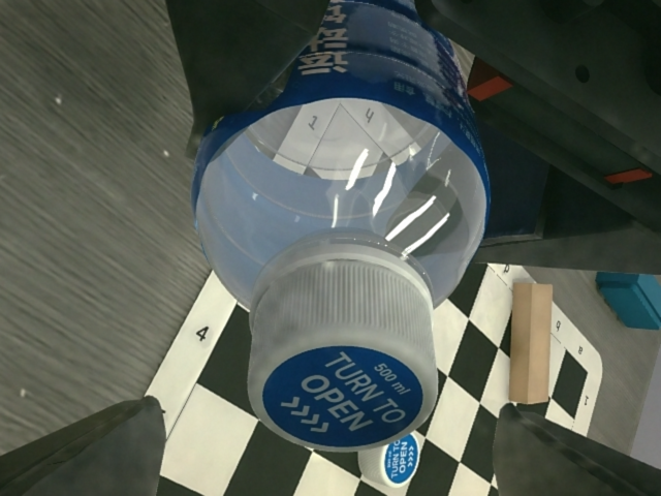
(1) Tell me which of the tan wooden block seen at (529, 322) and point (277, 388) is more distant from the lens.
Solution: The tan wooden block seen at (529, 322).
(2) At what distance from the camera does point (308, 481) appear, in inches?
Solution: Approximately 12.5 inches.
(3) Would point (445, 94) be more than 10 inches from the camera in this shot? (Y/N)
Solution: N.
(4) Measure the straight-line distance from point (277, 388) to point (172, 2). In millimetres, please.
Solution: Approximately 59 millimetres.
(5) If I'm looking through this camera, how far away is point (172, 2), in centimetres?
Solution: Approximately 9.9 centimetres.
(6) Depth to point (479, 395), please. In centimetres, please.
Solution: Approximately 41.0 centimetres.
